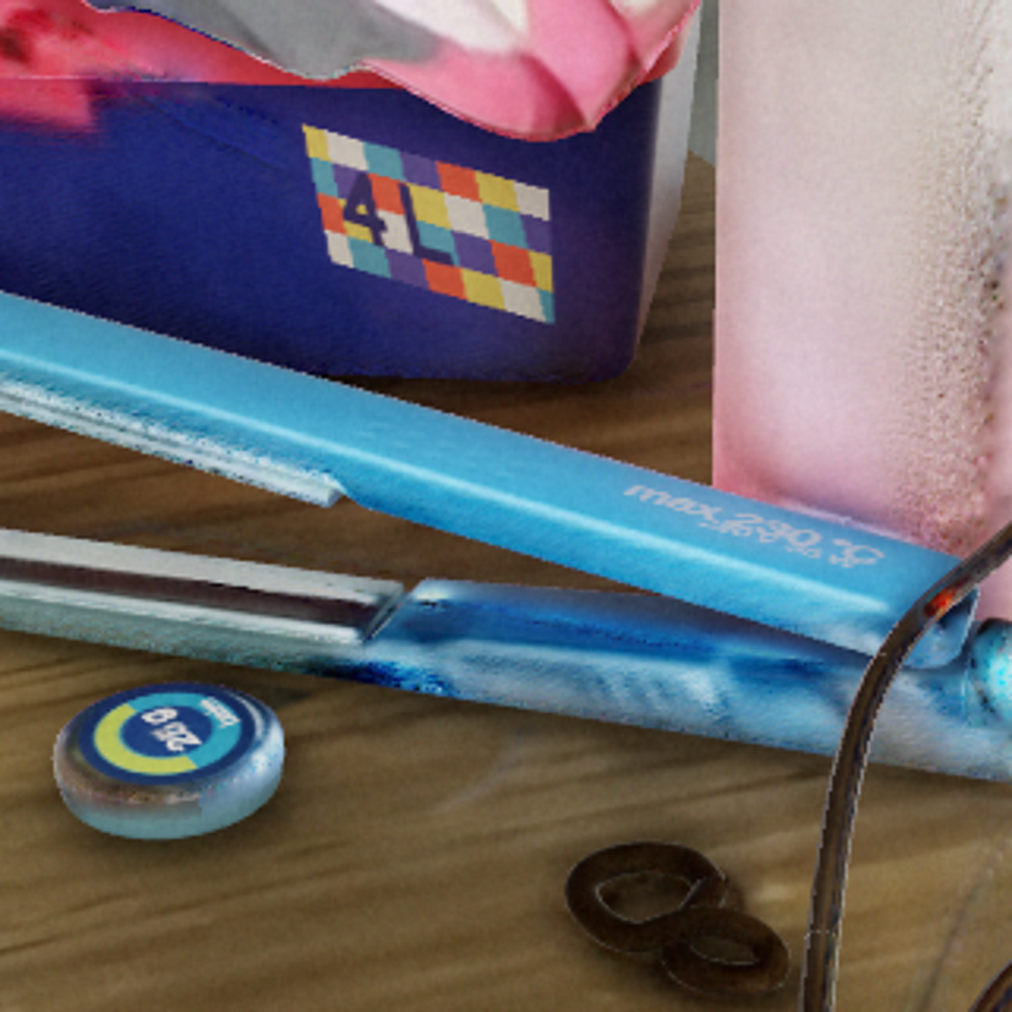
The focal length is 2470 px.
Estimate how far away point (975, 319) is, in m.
0.480
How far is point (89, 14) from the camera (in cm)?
61.5
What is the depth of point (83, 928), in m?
0.446
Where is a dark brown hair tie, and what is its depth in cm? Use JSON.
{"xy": [761, 982], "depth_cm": 42.3}
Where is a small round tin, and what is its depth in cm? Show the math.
Location: (124, 742)
Edges: (53, 759), (283, 759)
Size in pixels = 283 − 53 = 230 px
True size ≈ 4.4 cm
Distance = focal length × true size / size in pixels = 2470 × 4.4 / 230 = 47.3 cm
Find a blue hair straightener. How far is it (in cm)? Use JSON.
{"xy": [777, 663], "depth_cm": 48.9}
